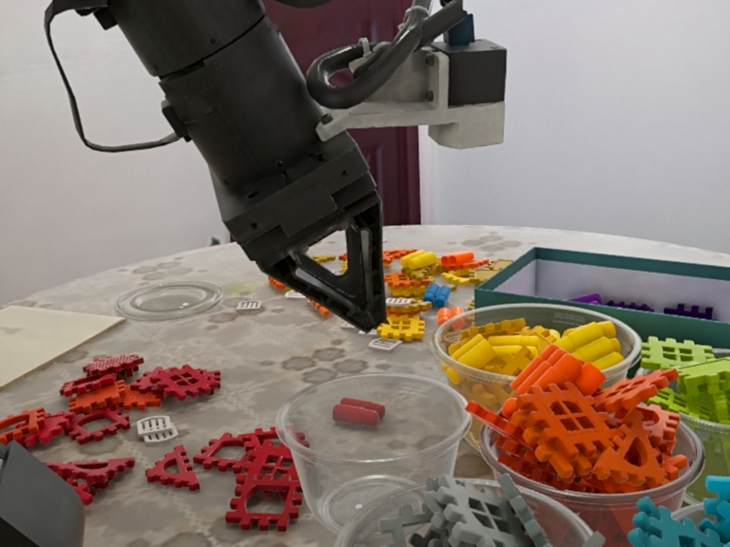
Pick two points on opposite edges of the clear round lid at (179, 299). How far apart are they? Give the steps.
Physical size ≈ 14.2 cm
Edge pixels: (114, 308), (224, 294)
Size in pixels = sqrt((224 - 114)^2 + (308 - 294)^2) = 111 px
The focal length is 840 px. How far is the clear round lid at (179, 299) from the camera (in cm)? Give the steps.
Depth = focal length * physical size / size in pixels = 840 * 14.2 / 111 = 107.5 cm
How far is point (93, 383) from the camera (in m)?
0.842
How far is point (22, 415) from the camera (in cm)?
79.3
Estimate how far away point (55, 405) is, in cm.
84.4
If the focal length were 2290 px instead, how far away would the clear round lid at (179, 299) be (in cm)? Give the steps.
Depth = focal length * physical size / size in pixels = 2290 * 14.2 / 111 = 293.0 cm
